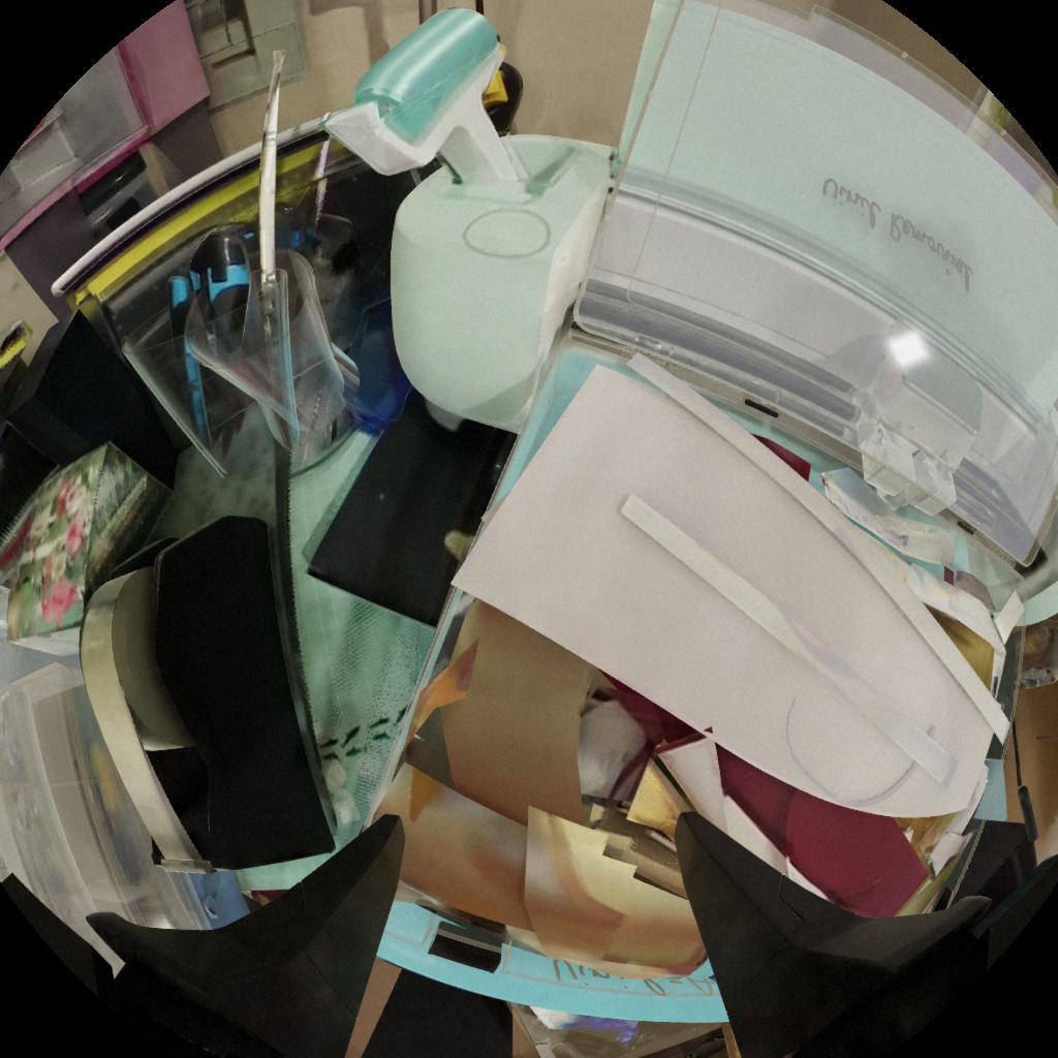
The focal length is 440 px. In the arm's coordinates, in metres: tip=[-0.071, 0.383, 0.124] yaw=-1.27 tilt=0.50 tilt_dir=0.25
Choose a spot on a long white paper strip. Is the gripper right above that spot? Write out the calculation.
Long white paper strip: pixel (848, 528)
Going straight down, the gripper lands at: (534, 801)
Offset right in the picture: about 0.131 m
Offset up in the picture: about 0.094 m
Picture right, in the arm's axes = (cos(yaw), sin(yaw)) = (cos(-1.27), sin(-1.27)) = (0.296, -0.955)
Picture up, in the arm's axes = (-sin(yaw), cos(yaw)) = (0.955, 0.296)
Move = offset right * picture right + offset up * picture up = 0.131 * (0.296, -0.955) + 0.094 * (0.955, 0.296) = (0.129, -0.097) m
Goal = tip + move = (-0.071, 0.383) + (0.129, -0.097) = (0.058, 0.286) m
Distance to move = sqrt(0.129^2 + (-0.097)^2) = 0.161 m
Lined up (within 0.02 m)? 0.161 >= 0.02, so no
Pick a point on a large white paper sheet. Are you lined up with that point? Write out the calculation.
Large white paper sheet: pixel (698, 636)
Going straight down, the gripper lands at: (534, 801)
Offset right in the picture: about 0.056 m
Offset up in the picture: about 0.056 m
Picture right, in the arm's axes = (cos(yaw), sin(yaw)) = (cos(-1.27), sin(-1.27)) = (0.296, -0.955)
Picture up, in the arm's axes = (-sin(yaw), cos(yaw)) = (0.955, 0.296)
Move = offset right * picture right + offset up * picture up = 0.056 * (0.296, -0.955) + 0.056 * (0.955, 0.296) = (0.070, -0.037) m
Goal = tip + move = (-0.071, 0.383) + (0.070, -0.037) = (-0.001, 0.346) m
Distance to move = sqrt(0.070^2 + (-0.037)^2) = 0.079 m
Lined up (within 0.02 m)? 0.079 >= 0.02, so no
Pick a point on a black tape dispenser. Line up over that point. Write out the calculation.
Black tape dispenser: pixel (192, 648)
Going straight down, the gripper lands at: (534, 801)
Offset right in the picture: about -0.154 m
Offset up in the picture: about 0.044 m
Picture right, in the arm's axes = (cos(yaw), sin(yaw)) = (cos(-1.27), sin(-1.27)) = (0.296, -0.955)
Picture up, in the arm's axes = (-sin(yaw), cos(yaw)) = (0.955, 0.296)
Move = offset right * picture right + offset up * picture up = -0.154 * (0.296, -0.955) + 0.044 * (0.955, 0.296) = (-0.004, 0.160) m
Goal = tip + move = (-0.071, 0.383) + (-0.004, 0.160) = (-0.075, 0.543) m
Distance to move = sqrt((-0.004)^2 + 0.160^2) = 0.160 m
Lined up before moving (within 0.02 m)? 0.160 >= 0.02, so no
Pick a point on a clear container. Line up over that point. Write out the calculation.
Clear container: pixel (197, 401)
Going straight down, the gripper lands at: (534, 801)
Offset right in the picture: about -0.180 m
Offset up in the picture: about 0.168 m
Picture right, in the arm's axes = (cos(yaw), sin(yaw)) = (cos(-1.27), sin(-1.27)) = (0.296, -0.955)
Picture up, in the arm's axes = (-sin(yaw), cos(yaw)) = (0.955, 0.296)
Move = offset right * picture right + offset up * picture up = -0.180 * (0.296, -0.955) + 0.168 * (0.955, 0.296) = (0.107, 0.222) m
Goal = tip + move = (-0.071, 0.383) + (0.107, 0.222) = (0.036, 0.605) m
Distance to move = sqrt(0.107^2 + 0.222^2) = 0.246 m
Lined up before moving (within 0.02 m)? 0.246 >= 0.02, so no
